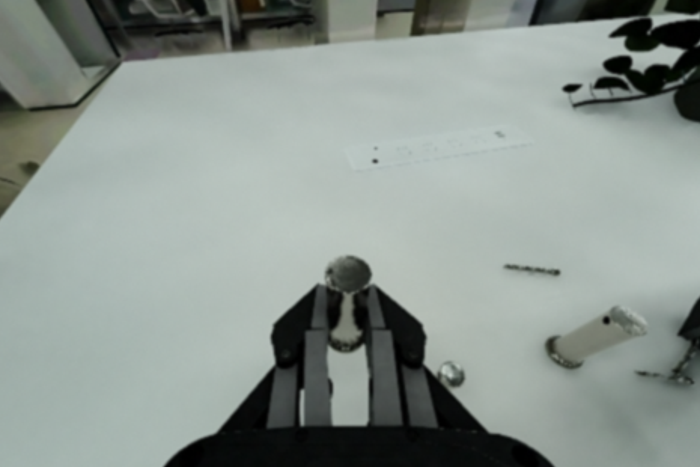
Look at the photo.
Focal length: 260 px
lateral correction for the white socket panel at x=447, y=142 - right
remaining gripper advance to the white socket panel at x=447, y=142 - 32.3 cm
